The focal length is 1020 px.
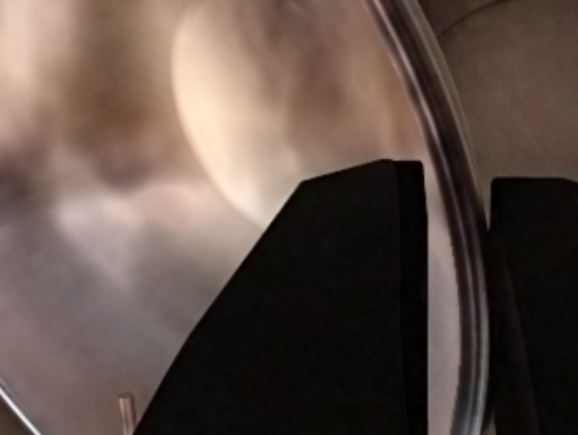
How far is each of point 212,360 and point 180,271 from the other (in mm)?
87

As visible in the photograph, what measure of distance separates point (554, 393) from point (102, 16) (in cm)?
9.7

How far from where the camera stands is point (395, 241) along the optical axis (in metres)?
0.072

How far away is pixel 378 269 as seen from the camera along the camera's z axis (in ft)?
0.224

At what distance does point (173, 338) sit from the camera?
147 millimetres

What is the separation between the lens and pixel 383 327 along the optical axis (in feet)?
0.203

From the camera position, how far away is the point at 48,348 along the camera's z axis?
0.149 m

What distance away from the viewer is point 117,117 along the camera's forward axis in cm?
14.5

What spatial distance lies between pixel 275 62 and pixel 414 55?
5.3cm

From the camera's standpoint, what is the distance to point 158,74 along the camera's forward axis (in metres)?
0.140

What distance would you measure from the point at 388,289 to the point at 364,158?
0.057m

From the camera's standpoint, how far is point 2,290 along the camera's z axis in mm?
150

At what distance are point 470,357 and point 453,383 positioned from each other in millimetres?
21

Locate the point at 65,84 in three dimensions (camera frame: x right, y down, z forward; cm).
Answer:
(-3.0, -1.8, 14.5)

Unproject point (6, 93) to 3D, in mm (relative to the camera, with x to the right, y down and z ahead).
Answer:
(-38, -17, 146)

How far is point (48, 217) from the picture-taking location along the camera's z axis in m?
0.151

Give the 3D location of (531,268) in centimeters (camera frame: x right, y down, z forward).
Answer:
(1.7, 0.4, 6.9)
